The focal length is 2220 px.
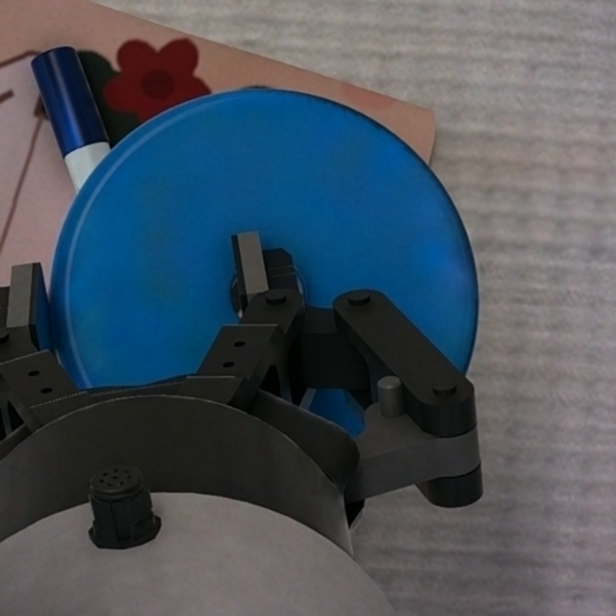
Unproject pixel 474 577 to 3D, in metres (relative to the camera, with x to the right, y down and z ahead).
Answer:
(0.049, 0.080, 0.660)

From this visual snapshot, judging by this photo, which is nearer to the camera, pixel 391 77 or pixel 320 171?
pixel 320 171

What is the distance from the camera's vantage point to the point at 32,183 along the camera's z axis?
2.185ft

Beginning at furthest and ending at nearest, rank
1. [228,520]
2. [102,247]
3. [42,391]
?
1. [102,247]
2. [42,391]
3. [228,520]

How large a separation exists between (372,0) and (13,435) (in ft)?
0.89

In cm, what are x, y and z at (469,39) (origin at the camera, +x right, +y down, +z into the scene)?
(5.0, -8.3, 68.3)

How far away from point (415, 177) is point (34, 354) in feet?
0.40

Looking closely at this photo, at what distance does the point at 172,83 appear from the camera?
2.207ft

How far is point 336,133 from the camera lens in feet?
1.79

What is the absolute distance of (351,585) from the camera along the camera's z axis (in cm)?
36.0

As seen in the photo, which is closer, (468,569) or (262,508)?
(262,508)

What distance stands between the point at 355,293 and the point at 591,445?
20.0 cm

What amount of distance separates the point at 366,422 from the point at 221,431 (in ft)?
0.21

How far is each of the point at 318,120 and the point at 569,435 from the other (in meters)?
0.17

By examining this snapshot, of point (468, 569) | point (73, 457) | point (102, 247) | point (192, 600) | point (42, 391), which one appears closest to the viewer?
point (192, 600)

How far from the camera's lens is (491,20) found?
2.245 feet

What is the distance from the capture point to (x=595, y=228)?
677 millimetres

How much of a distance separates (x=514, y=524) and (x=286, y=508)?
28.8cm

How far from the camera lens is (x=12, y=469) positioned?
1.313 ft

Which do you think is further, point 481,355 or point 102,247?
point 481,355

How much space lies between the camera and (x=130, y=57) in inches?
26.51

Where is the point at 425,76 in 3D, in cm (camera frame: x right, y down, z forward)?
(3.6, -7.1, 68.1)

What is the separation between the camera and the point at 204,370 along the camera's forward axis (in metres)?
0.46
